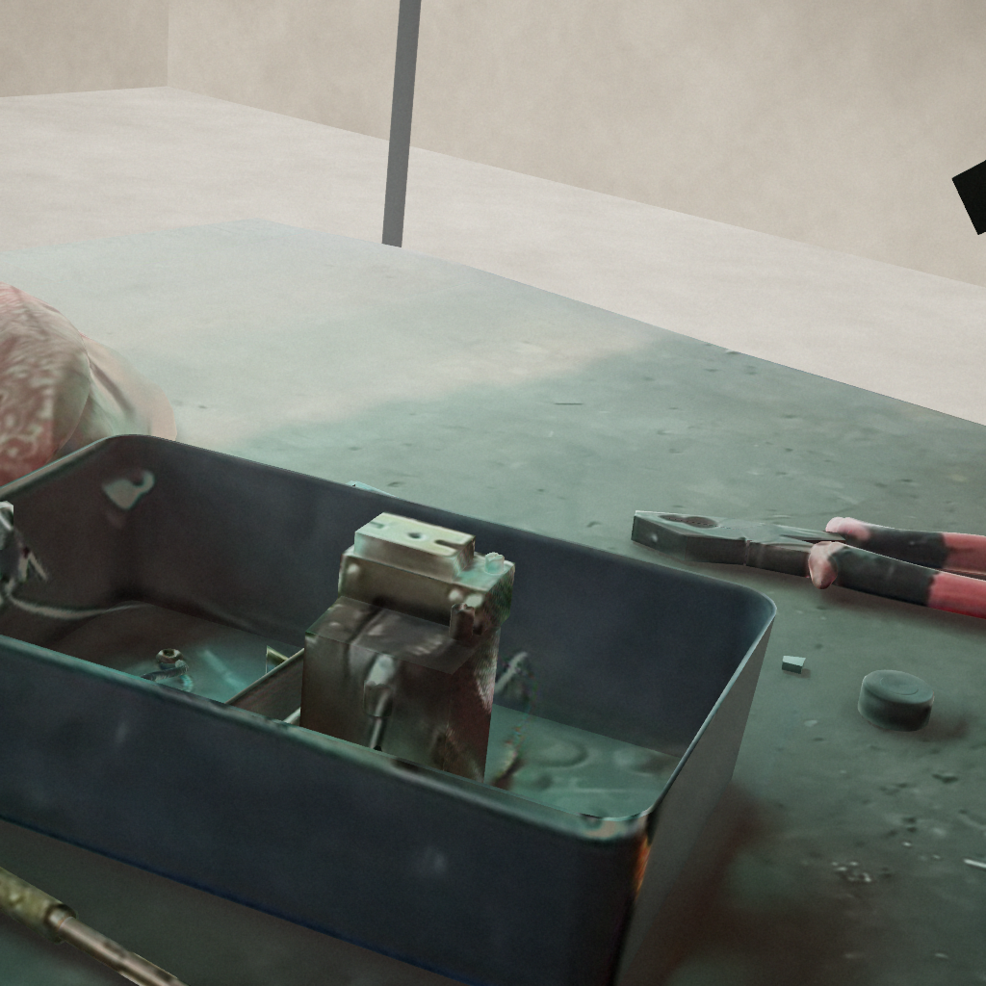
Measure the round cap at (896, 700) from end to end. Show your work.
True size: about 2.3 cm
Endpoints: (859, 692), (931, 708)
Apparent size = sqrt((931 - 859)^2 + (708 - 692)^2) = 74 px
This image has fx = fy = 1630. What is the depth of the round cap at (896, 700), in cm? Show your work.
Depth = focal length * true size / apparent size = 1630 * 2.3 / 74 = 50.7 cm
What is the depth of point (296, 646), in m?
0.527
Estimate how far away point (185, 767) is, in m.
0.390
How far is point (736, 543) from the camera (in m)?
0.624
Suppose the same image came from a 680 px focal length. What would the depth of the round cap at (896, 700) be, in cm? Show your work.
Depth = focal length * true size / apparent size = 680 * 2.3 / 74 = 21.1 cm
